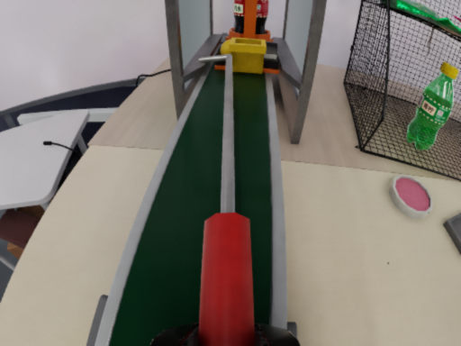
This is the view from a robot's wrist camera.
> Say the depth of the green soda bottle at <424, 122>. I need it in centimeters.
29.0 centimeters
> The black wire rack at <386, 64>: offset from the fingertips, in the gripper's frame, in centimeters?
right by 20.0 centimeters, then up by 20.4 centimeters, then forward by 15.2 centimeters
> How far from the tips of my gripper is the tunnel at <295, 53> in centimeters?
35.2 centimeters
